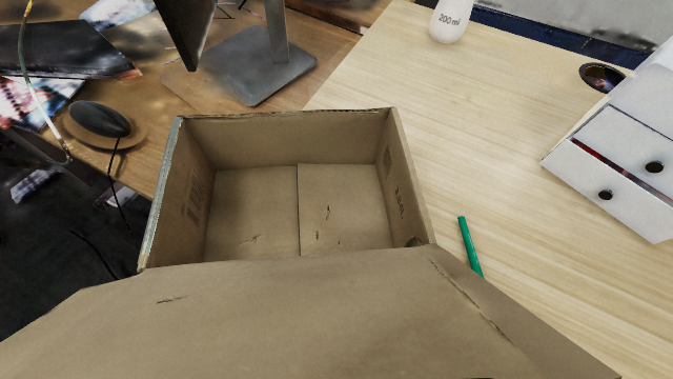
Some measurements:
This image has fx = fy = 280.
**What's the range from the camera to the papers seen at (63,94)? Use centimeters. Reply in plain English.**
The estimated depth of the papers seen at (63,94) from the camera is 54.6 cm.

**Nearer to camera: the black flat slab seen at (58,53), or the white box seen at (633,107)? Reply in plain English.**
Of the white box seen at (633,107) and the black flat slab seen at (58,53), the one nearer the lens is the white box.

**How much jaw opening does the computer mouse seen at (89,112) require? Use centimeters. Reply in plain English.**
The width of the computer mouse seen at (89,112) is 5.2 cm.

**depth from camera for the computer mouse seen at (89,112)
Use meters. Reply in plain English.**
The computer mouse seen at (89,112) has a depth from the camera of 0.491 m.

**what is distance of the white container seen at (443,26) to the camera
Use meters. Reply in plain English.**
From the lens, the white container seen at (443,26) is about 0.530 m away.

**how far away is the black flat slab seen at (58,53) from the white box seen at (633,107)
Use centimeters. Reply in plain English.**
The distance from the white box seen at (633,107) to the black flat slab seen at (58,53) is 94.9 cm.

